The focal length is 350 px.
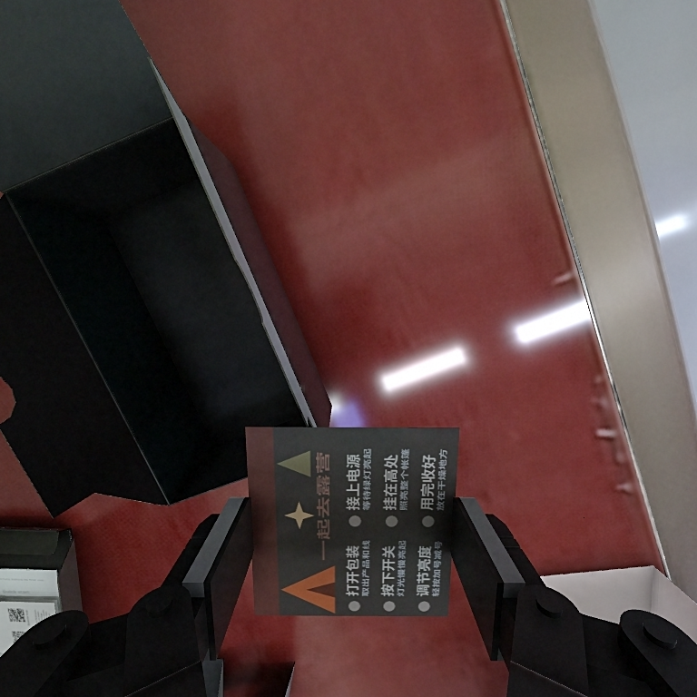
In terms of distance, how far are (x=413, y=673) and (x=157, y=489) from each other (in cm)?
28.4

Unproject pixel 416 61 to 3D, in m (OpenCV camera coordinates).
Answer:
(0.043, -0.181, 0.222)

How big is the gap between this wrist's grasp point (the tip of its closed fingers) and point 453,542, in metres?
0.03

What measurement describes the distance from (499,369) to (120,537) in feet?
1.07

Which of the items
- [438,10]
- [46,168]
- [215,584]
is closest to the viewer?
[215,584]

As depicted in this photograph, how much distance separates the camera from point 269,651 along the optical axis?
11.96 inches

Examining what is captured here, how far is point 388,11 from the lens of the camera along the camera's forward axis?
21.7 centimetres

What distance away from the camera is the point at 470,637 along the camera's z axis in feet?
0.99

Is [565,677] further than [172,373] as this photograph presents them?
No

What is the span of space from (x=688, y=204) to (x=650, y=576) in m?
1.12

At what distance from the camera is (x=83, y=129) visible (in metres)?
0.16

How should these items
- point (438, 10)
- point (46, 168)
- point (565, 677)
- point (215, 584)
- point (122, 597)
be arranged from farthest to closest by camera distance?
1. point (122, 597)
2. point (438, 10)
3. point (46, 168)
4. point (215, 584)
5. point (565, 677)

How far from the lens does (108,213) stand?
0.23 meters

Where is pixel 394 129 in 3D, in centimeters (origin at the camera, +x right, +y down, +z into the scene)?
(3.0, -14.2, 22.9)

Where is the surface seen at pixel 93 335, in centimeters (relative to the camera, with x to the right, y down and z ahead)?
(-13.8, -0.7, 19.1)

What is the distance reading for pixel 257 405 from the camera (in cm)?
26.2

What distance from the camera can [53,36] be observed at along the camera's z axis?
0.14 meters

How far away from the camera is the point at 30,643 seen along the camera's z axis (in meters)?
0.07

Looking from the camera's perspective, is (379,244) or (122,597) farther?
(122,597)

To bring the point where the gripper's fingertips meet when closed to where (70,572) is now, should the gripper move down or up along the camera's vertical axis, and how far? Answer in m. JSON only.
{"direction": "down", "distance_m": 0.106}

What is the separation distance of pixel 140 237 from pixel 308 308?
12.3 cm

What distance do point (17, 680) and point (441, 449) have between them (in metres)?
0.11

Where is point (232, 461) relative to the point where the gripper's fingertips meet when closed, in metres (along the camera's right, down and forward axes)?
(-0.076, 0.013, 0.107)

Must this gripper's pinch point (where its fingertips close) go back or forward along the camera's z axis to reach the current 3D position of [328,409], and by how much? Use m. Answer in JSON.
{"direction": "forward", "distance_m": 0.124}

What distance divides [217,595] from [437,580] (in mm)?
76

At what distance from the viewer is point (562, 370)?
258mm
